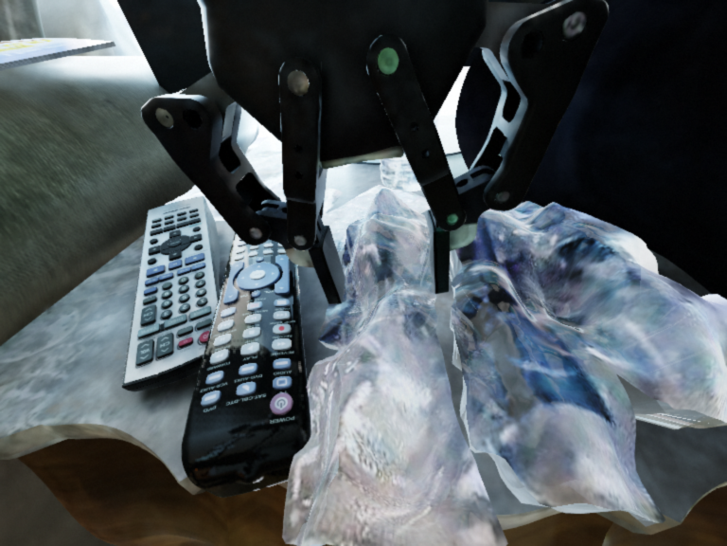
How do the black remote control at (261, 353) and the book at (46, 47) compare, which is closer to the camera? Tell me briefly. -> Looks like the black remote control.
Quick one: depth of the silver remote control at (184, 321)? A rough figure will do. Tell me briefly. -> Roughly 6 in.
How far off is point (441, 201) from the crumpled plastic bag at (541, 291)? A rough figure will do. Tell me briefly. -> Approximately 3 in.
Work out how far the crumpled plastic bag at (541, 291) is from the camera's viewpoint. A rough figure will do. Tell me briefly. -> Around 6 in.
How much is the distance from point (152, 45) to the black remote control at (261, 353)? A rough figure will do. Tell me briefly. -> That's roughly 17 in.
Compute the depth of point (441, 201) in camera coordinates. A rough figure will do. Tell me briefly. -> Depth: 4 in.
